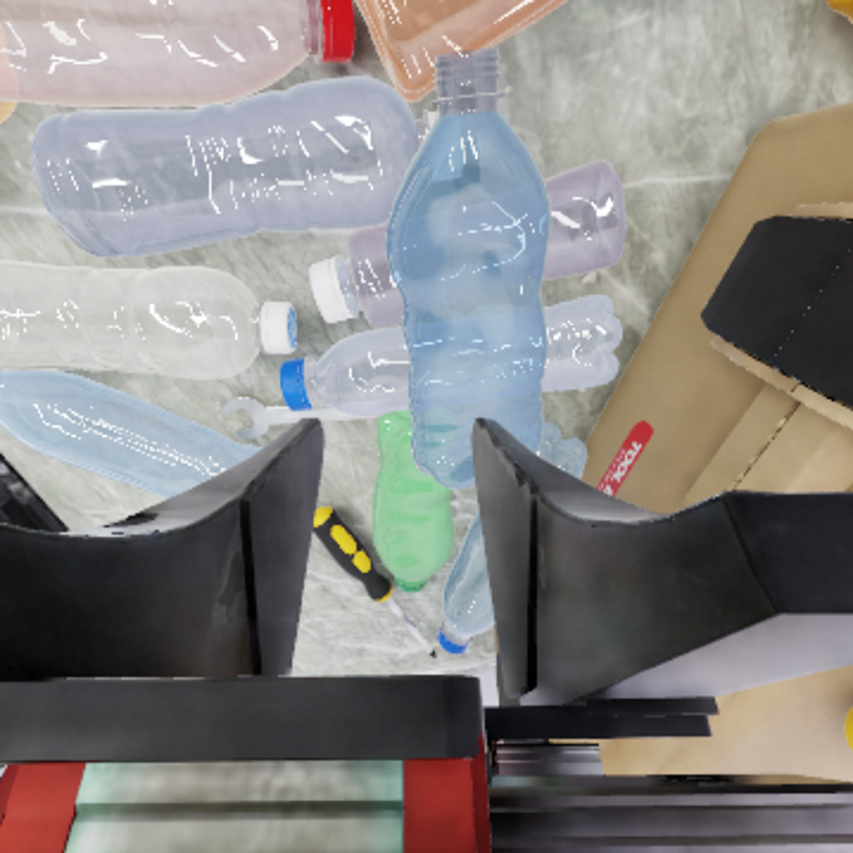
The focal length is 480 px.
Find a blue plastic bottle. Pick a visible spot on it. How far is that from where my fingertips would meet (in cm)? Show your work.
Where the fingertips would meet: at (398, 411), depth ~ 14.5 cm
Blue plastic bottle: at (478, 205), depth ~ 20.6 cm
Forward = object depth - fingertip depth = 20.6 - 14.5 = 6.1 cm
Right of the fingertips ~ 3.2 cm
Down from the fingertips ~ -9.4 cm
Total distance = sqrt(forward**2 + right**2 + down**2) = sqrt(6.1**2 + 3.2**2 + (-9.4)**2) = 11.7 cm
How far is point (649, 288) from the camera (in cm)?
31.4
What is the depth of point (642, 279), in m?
0.311
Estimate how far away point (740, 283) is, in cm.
20.4
